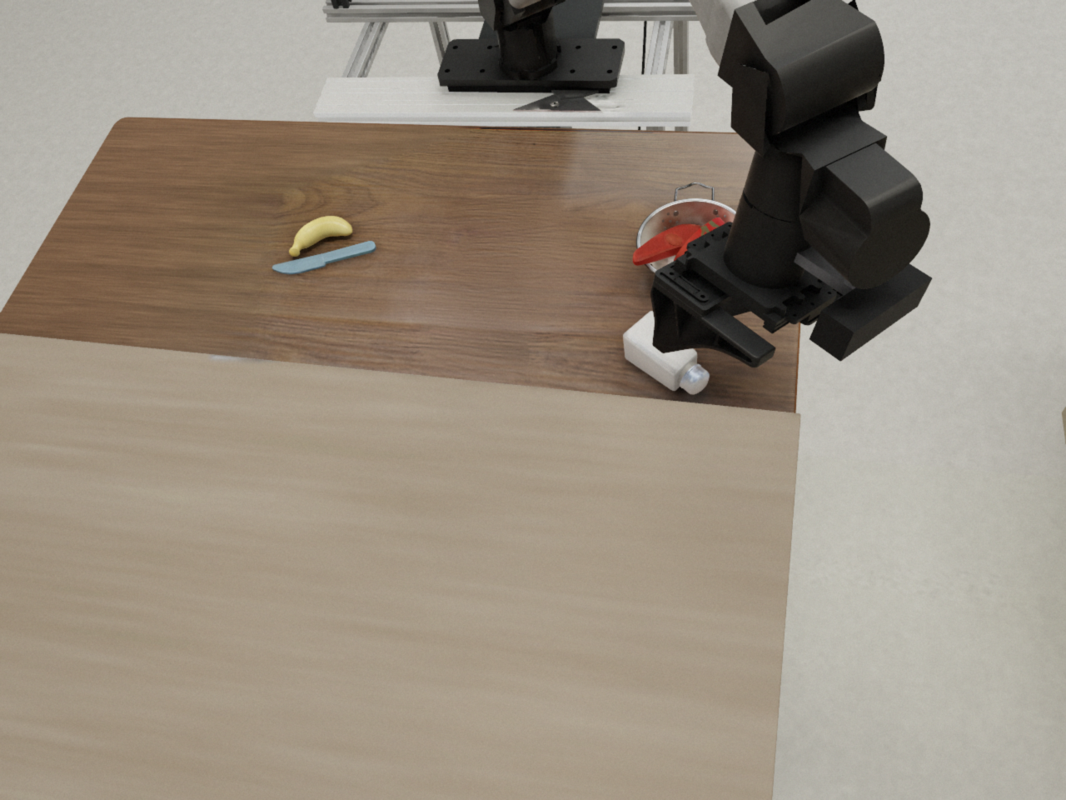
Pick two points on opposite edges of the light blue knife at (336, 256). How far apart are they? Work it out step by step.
Real size ≈ 10.1 cm
Opposite edges: (277, 271), (376, 246)
Size in pixels = √((376 - 277)² + (271 - 246)²) = 102 px
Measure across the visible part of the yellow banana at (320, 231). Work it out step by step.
Real size ≈ 5.6 cm
Opposite edges: (294, 242), (346, 221)
Size in pixels = √((346 - 294)² + (242 - 221)²) = 56 px
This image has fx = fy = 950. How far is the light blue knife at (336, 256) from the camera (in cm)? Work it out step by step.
Depth = focal length · real size / size in pixels = 950 · 10.1 / 102 = 94.1 cm
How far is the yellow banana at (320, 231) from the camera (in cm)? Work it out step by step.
Depth = focal length · real size / size in pixels = 950 · 5.6 / 56 = 95.0 cm
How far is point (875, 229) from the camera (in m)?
0.539
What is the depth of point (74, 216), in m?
1.028
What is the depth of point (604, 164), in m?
0.962
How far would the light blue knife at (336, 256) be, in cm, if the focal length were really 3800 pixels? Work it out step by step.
Depth = focal length · real size / size in pixels = 3800 · 10.1 / 102 = 376.3 cm
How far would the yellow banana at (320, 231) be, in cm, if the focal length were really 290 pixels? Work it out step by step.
Depth = focal length · real size / size in pixels = 290 · 5.6 / 56 = 29.0 cm
